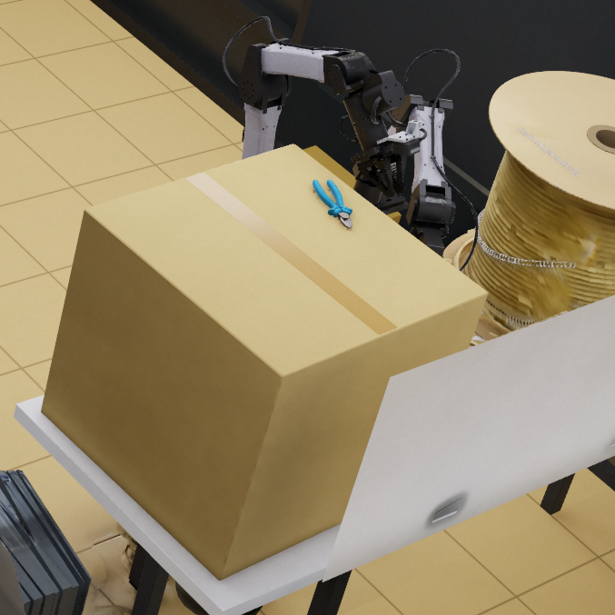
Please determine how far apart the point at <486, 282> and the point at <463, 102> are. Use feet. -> ~5.1 feet
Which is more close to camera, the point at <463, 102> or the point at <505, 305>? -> the point at <505, 305>
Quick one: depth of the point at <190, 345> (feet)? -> ~13.2 feet
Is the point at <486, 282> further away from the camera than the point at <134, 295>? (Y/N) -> Y
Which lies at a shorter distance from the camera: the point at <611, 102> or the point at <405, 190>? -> the point at <611, 102>
